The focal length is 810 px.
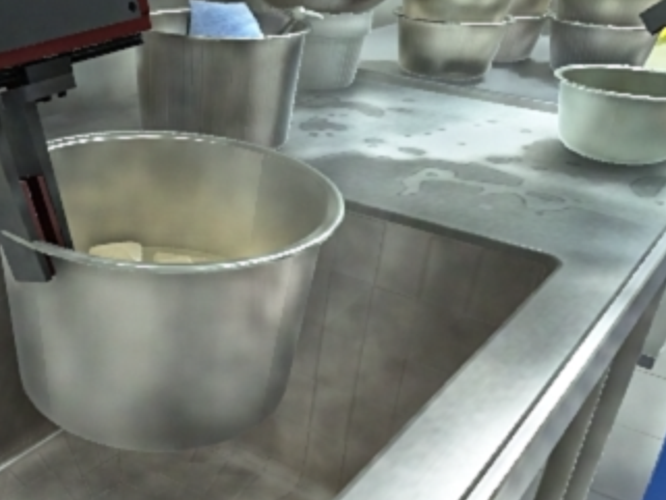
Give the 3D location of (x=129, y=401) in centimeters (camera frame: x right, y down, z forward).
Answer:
(-9.4, 6.9, 36.0)

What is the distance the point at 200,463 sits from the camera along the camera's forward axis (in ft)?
3.119

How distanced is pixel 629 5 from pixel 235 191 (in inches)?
39.85

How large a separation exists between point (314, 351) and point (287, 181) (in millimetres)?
448

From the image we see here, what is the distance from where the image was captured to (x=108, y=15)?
0.349 meters

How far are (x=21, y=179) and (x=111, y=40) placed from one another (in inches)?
2.87

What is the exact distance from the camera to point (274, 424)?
0.936m

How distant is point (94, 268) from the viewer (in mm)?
329

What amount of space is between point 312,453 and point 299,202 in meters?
0.538

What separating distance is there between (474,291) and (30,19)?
0.533m

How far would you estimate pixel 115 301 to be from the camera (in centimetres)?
33.5

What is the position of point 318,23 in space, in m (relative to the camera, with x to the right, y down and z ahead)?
(-0.029, -0.297, 1.167)

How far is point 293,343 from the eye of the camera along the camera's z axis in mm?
411

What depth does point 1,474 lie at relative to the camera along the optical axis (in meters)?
0.877

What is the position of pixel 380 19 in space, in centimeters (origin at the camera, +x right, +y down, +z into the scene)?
(7.7, -44.2, 173.5)

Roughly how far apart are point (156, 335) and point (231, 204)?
0.151 metres

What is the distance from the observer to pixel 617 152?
973mm

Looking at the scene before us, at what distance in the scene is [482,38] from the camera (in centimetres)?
129.1
